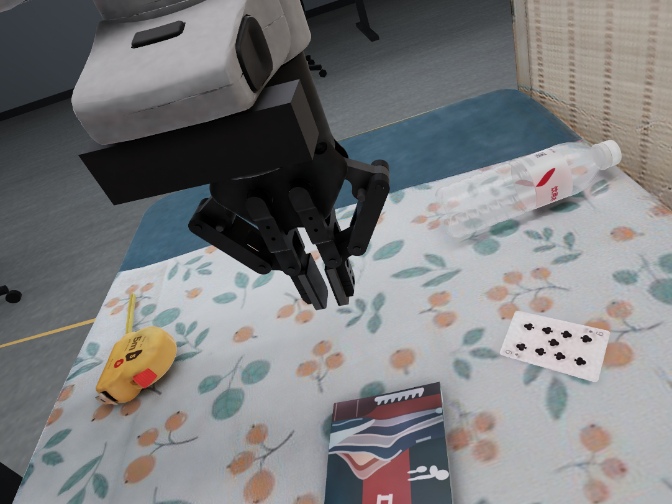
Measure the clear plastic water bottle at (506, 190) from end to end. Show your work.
Real size ≈ 21.4 cm
Endpoints: (439, 216), (610, 153)
Apparent size = √((610 − 439)² + (216 − 153)²) = 182 px
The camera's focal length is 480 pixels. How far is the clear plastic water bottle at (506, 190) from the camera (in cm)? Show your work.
Depth = focal length × real size / apparent size = 480 × 21.4 / 182 = 56.4 cm
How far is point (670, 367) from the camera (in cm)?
38.8
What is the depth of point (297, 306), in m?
0.565
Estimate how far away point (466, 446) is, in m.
0.383
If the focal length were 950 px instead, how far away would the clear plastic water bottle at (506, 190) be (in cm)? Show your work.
Depth = focal length × real size / apparent size = 950 × 21.4 / 182 = 111.7 cm
